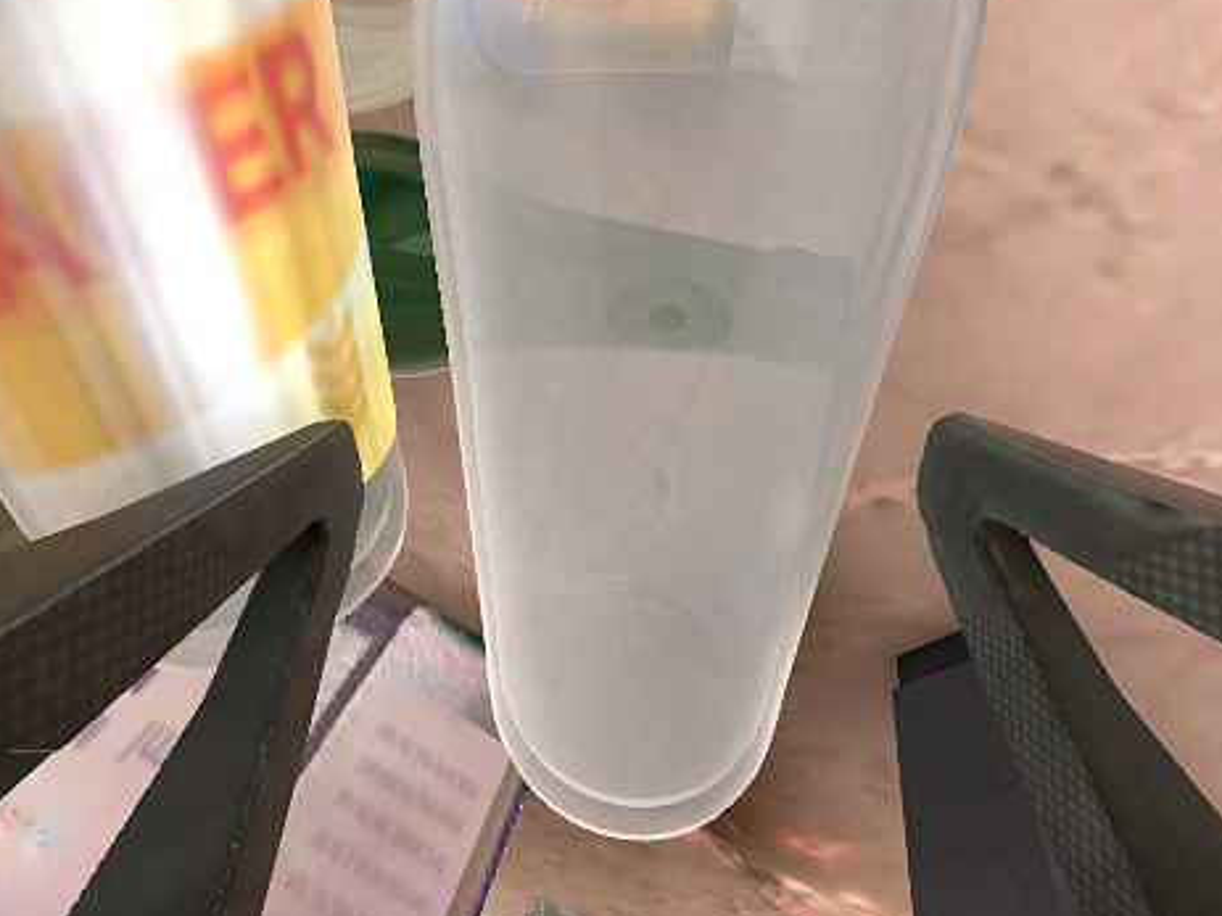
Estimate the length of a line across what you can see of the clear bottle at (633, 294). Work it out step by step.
Physical size ≈ 5.9 cm
Edge pixels: (441, 294), (907, 294)
Apparent size = 907 - 441 = 466 px
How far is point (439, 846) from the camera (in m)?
0.263
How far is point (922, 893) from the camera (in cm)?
17.2
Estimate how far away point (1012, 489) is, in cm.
7.0
